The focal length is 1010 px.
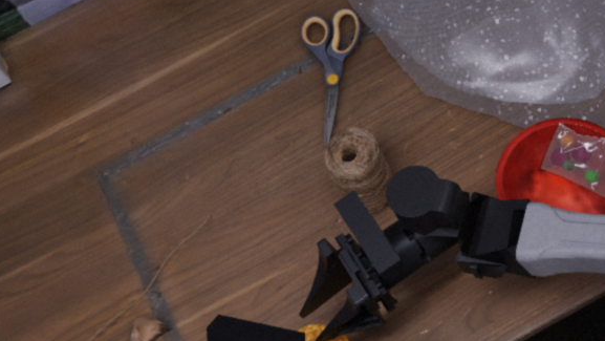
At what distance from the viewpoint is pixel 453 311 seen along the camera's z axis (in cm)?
119.8

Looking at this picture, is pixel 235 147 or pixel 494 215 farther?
pixel 235 147

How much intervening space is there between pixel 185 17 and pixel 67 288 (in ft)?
1.348

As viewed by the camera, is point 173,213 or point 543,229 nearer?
point 543,229

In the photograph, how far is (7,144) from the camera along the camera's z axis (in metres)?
1.422

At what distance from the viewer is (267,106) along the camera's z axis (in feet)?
4.473

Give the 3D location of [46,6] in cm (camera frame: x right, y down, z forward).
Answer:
(-36.6, -23.5, 149.0)

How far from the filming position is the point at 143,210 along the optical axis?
4.390 ft

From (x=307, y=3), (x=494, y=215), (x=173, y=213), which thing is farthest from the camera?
(x=307, y=3)

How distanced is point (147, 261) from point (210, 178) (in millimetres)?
133

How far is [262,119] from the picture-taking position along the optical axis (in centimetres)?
135.7

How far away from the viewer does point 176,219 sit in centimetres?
132.3

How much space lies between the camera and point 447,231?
3.371 feet

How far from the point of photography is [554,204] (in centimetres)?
122.2

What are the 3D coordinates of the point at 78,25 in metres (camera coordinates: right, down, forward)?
(-0.319, -0.207, 1.480)

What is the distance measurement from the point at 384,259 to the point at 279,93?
0.437m

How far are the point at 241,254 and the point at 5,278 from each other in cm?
31.1
